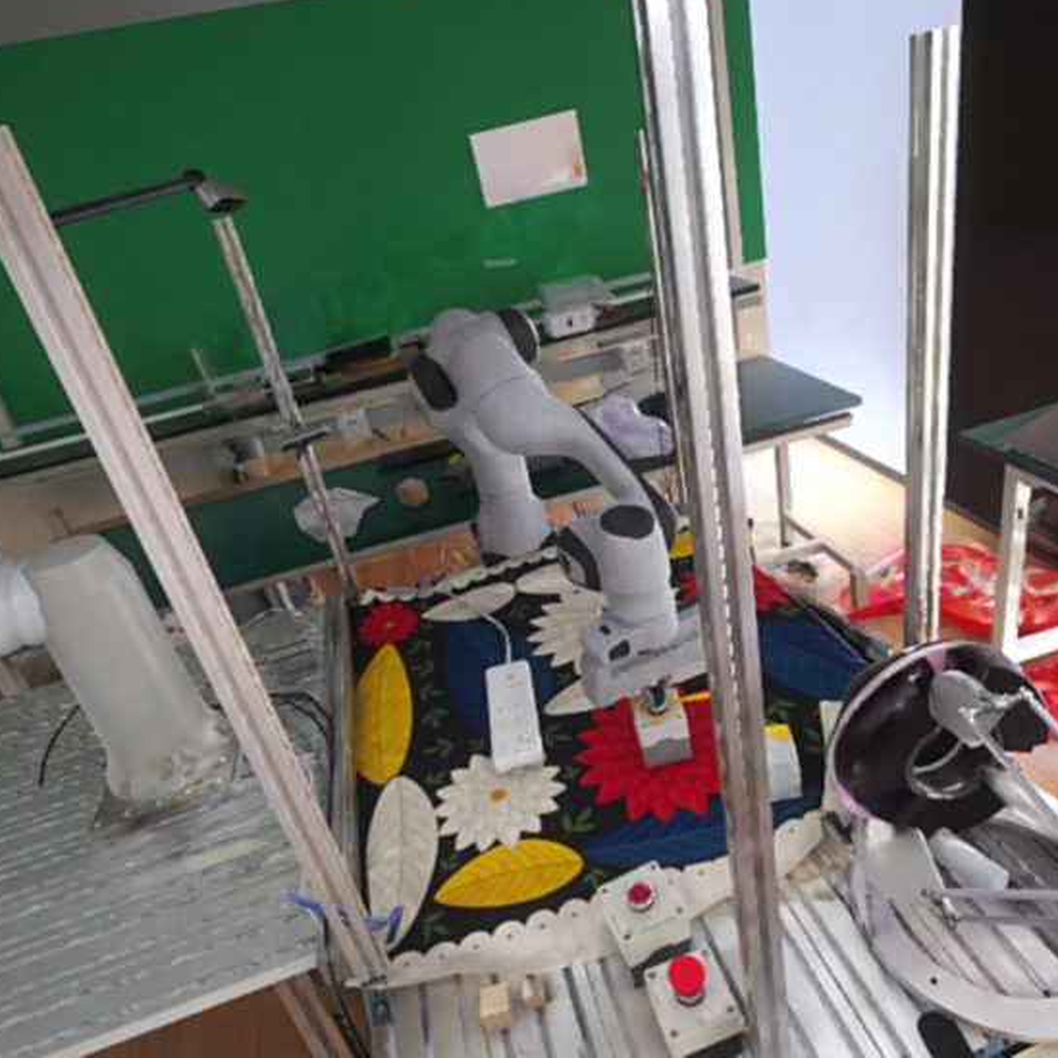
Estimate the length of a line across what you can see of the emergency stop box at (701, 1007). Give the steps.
Real span ≈ 8.1 cm
Endpoints: (657, 1024), (732, 996)
Span in pixels = √((732 − 657)² + (1024 − 996)²) = 80 px
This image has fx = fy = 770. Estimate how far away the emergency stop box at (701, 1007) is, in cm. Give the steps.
Distance = focal length × real span / span in pixels = 770 × 8.1 / 80 = 78.0 cm
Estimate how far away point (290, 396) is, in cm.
141.4
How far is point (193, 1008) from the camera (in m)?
0.836
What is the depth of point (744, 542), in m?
0.488
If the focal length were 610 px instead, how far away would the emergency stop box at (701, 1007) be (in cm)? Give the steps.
Distance = focal length × real span / span in pixels = 610 × 8.1 / 80 = 61.8 cm
